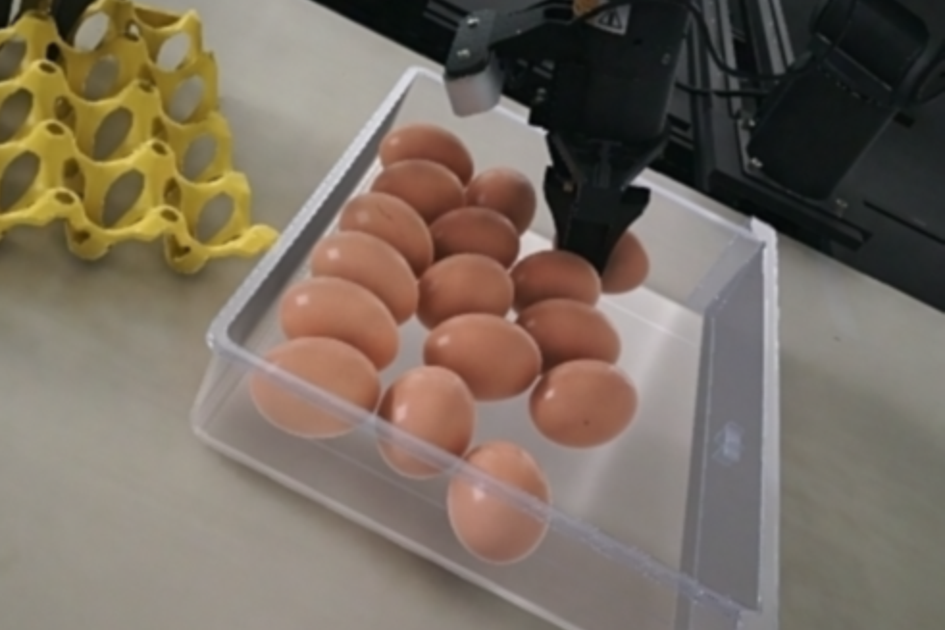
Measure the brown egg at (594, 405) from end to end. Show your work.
Real size ≈ 5.3 cm
Edges: (527, 405), (638, 405)
Size in the image = 638 − 527 = 111 px
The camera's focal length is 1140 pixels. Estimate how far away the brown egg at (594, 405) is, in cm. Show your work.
Depth = focal length × real size / size in the image = 1140 × 5.3 / 111 = 54.4 cm
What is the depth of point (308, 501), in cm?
47.2
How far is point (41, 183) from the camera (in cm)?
50.3
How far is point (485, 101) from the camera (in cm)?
57.0
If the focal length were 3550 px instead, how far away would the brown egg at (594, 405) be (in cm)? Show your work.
Depth = focal length × real size / size in the image = 3550 × 5.3 / 111 = 169.5 cm
